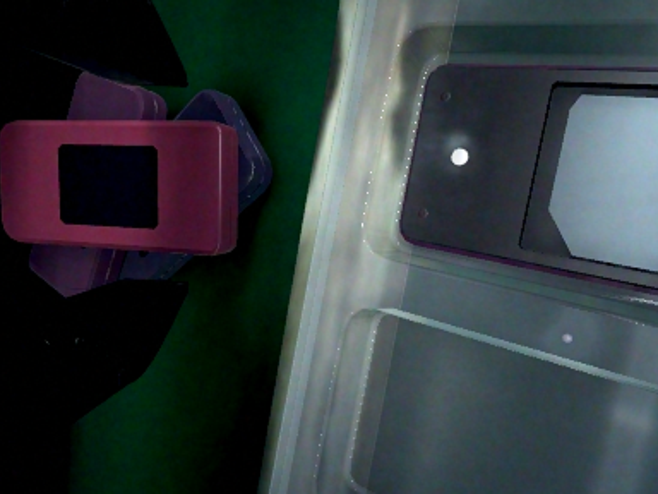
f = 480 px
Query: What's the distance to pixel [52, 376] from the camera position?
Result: roughly 118 mm
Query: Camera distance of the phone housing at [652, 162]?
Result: roughly 113 mm
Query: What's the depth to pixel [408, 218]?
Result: roughly 142 mm
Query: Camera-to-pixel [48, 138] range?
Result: roughly 210 mm
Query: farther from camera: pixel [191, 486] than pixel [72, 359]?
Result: yes
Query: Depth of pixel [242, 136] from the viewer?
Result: roughly 208 mm
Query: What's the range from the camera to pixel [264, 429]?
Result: roughly 220 mm
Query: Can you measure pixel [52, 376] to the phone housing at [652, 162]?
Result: roughly 154 mm
